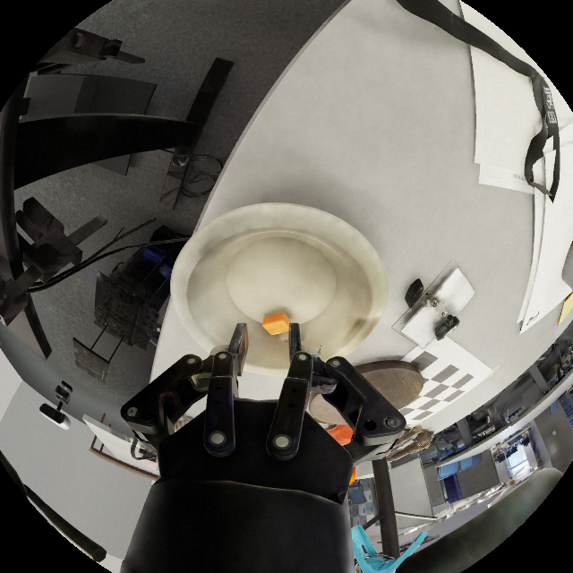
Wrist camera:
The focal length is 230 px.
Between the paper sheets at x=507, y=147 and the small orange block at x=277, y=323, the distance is 26.3cm.
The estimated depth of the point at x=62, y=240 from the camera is 17.5cm.
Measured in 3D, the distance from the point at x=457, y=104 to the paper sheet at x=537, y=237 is 18.5cm.
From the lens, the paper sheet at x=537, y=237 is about 14.6cm away.
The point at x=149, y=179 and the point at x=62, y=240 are 79.6cm apart.
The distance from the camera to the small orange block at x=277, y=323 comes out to 19.5cm.
